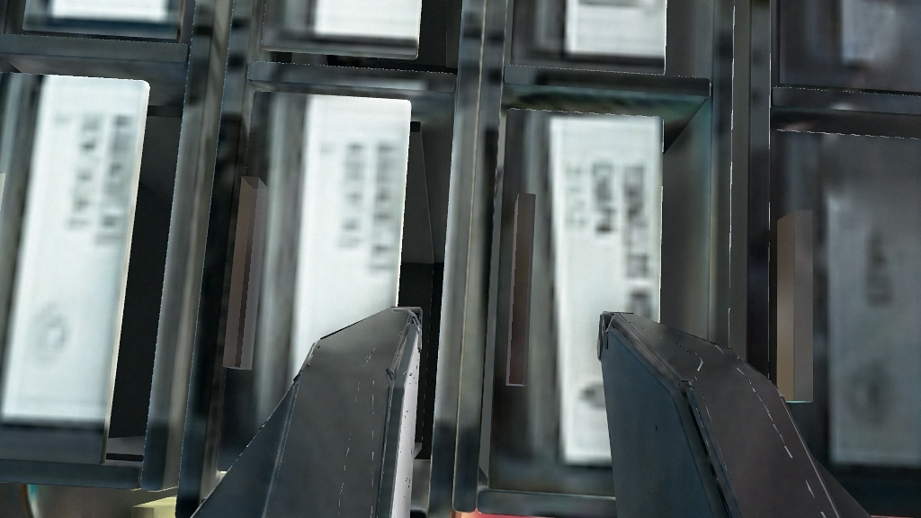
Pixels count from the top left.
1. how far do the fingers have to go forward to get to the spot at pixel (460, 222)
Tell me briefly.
About 1.4 cm.
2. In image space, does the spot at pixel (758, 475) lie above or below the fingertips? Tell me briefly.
In the shot, the spot at pixel (758, 475) is below the fingertips.
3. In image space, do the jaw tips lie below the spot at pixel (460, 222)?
Yes.
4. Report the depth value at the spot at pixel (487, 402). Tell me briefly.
The depth is 14.7 cm.
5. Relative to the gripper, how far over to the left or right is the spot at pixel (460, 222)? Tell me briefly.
It comes to 0.6 cm left.
